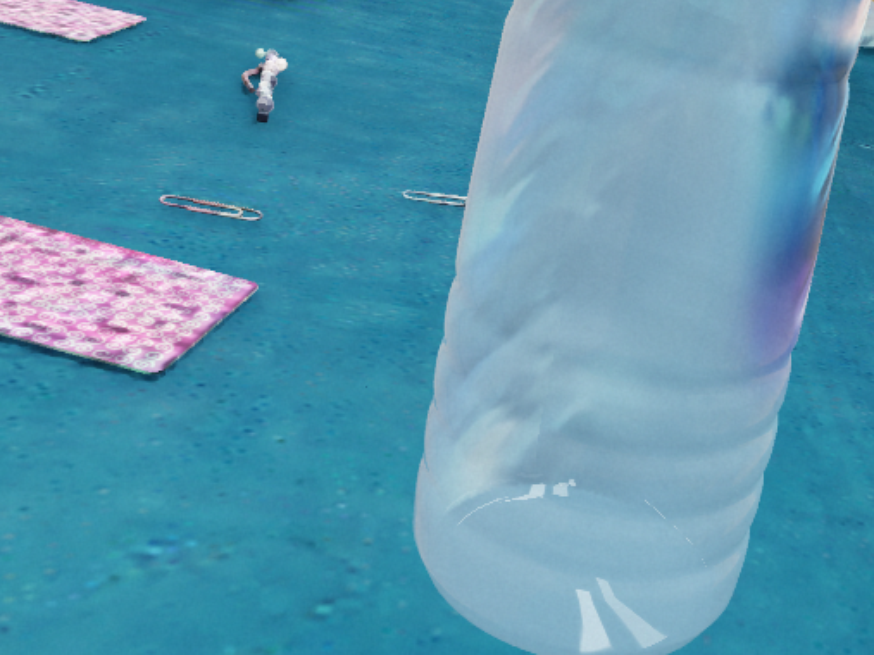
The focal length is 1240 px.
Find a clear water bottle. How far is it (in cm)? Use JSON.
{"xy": [671, 28], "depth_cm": 17.8}
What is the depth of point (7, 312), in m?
0.288
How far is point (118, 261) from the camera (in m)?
0.325
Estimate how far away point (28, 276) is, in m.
0.307
